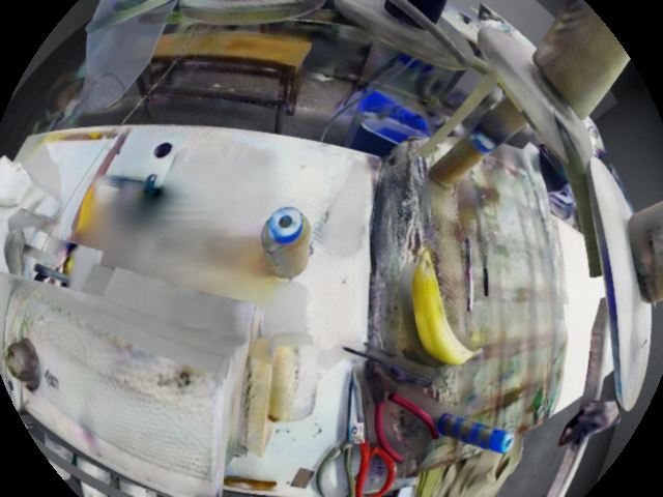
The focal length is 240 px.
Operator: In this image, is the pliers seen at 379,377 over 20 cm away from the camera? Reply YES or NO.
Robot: YES
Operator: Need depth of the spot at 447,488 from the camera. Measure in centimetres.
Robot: 42.3 cm
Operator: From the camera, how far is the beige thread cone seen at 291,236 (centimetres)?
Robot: 20.6 cm
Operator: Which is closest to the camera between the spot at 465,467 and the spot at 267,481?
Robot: the spot at 267,481
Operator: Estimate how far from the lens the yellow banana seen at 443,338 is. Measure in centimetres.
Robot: 27.4 cm
